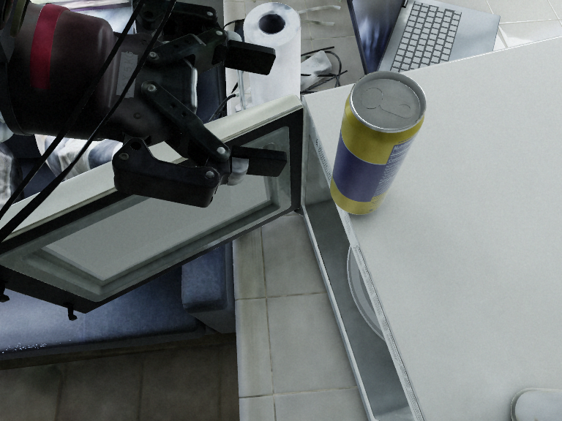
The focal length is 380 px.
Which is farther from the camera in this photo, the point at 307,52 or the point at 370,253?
the point at 307,52

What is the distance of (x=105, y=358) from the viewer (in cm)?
149.3

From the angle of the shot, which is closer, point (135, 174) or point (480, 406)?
point (135, 174)

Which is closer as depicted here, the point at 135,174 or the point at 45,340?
the point at 135,174

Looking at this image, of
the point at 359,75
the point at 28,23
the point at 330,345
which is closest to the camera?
the point at 28,23

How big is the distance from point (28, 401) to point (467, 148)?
1.740m

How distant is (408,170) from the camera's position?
1.335ft

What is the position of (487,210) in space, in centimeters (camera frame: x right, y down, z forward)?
(21.1, 0.0, 38.5)

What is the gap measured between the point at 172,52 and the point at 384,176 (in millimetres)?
184

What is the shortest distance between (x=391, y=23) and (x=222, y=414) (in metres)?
1.391

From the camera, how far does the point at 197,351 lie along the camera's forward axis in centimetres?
149.7

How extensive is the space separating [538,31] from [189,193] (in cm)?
105.6

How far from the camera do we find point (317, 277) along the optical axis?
2.211ft

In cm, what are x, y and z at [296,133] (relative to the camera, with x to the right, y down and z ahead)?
(1.9, -10.0, 49.0)

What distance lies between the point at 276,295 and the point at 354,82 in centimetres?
51.3

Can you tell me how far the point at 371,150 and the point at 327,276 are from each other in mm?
379

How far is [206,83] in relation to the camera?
124.6 centimetres

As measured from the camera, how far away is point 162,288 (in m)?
1.171

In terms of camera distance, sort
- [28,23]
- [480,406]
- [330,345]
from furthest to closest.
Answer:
1. [330,345]
2. [480,406]
3. [28,23]

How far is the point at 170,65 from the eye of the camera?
0.248 metres

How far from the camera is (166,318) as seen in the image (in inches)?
44.50

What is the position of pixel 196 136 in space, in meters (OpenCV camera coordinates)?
(-0.051, -0.045, 0.227)

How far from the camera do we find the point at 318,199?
26.25 inches
